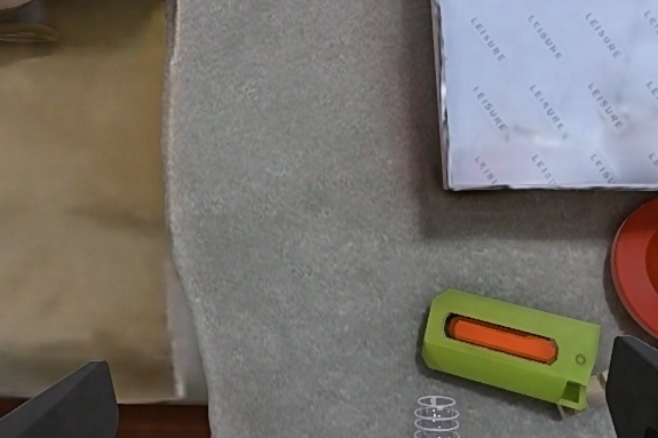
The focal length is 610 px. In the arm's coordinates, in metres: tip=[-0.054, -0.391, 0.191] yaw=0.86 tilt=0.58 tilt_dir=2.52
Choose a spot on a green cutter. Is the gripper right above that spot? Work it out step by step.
Green cutter: at (542, 382)
Where the gripper would land: (385, 296)
Offset right in the image ≈ 0.065 m
Offset up in the image ≈ -0.034 m
Image right, in the arm's axes = (cos(yaw), sin(yaw)) = (cos(0.86), sin(0.86)) = (0.652, 0.758)
Image up, in the arm's axes = (-sin(yaw), cos(yaw)) = (-0.758, 0.652)
Move = offset right × image right + offset up × image up = 0.065 × (0.652, 0.758) + (-0.034) × (-0.758, 0.652) = (0.068, 0.027) m
Goal = tip + move = (-0.054, -0.391) + (0.068, 0.027) = (0.014, -0.364) m
Distance to move = √(0.068² + 0.027²) = 0.073 m
Lined up (within 0.02 m)? 0.073 ≥ 0.02, so no
